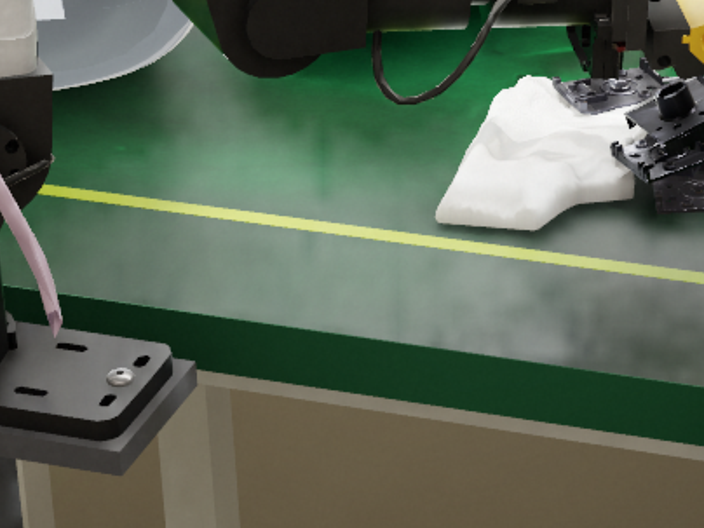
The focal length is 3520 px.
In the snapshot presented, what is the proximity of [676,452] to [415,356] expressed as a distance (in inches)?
5.34

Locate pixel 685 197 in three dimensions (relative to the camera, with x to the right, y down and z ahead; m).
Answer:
(0.158, -0.031, 1.664)

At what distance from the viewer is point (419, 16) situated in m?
1.539

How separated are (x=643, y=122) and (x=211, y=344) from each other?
24.2 cm

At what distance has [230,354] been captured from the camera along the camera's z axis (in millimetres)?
1597

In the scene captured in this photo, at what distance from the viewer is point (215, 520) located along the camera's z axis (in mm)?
2513

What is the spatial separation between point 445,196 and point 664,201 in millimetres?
104

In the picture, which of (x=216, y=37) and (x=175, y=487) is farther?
(x=175, y=487)

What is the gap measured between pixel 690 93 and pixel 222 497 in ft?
3.012

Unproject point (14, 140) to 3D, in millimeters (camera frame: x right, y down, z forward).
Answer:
(-141, -52, 1473)

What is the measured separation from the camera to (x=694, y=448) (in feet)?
5.250

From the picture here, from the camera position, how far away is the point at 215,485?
250.3cm

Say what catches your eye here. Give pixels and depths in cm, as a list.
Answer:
- flat black plate [699, 157]: 165.9 cm
- white cloth [560, 162]: 166.5 cm

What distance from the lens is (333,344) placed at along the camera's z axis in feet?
5.162

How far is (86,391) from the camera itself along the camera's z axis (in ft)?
4.940

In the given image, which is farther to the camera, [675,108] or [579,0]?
[675,108]

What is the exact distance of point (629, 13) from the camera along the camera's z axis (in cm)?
154.1
